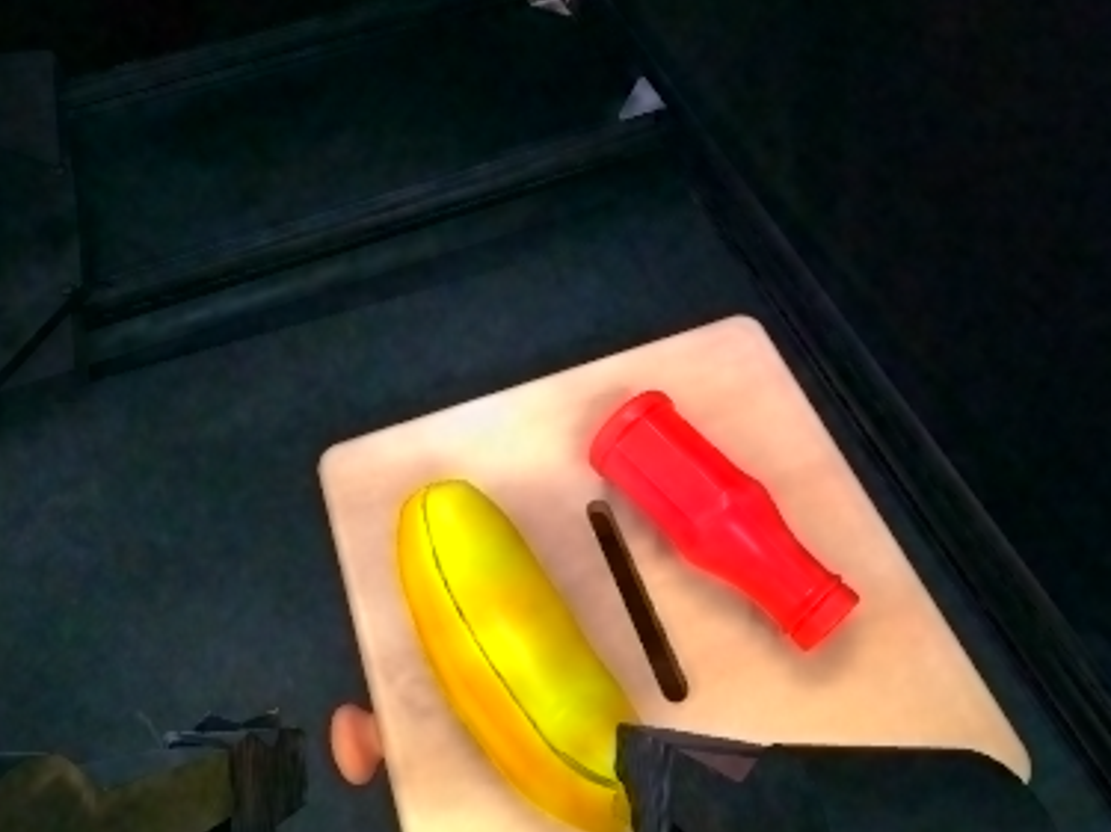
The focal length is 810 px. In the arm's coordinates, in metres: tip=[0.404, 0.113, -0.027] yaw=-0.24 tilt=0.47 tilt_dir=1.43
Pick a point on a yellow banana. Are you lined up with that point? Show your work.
Yellow banana: pixel (475, 620)
Spot straight below the gripper: (493, 790)
Offset right in the image ≈ -0.002 m
Offset up in the image ≈ 0.033 m
Image right, in the arm's axes = (cos(yaw), sin(yaw)) = (cos(-0.24), sin(-0.24)) = (0.971, -0.238)
Image up, in the arm's axes = (-sin(yaw), cos(yaw)) = (0.238, 0.971)
Move = offset right × image right + offset up × image up = -0.002 × (0.971, -0.238) + 0.033 × (0.238, 0.971) = (0.006, 0.033) m
Target = tip + move = (0.404, 0.113) + (0.006, 0.033) = (0.410, 0.146) m
Length of the move = √(0.006² + 0.033²) = 0.034 m
Lined up (within 0.02 m)? 0.034 ≥ 0.02, so no
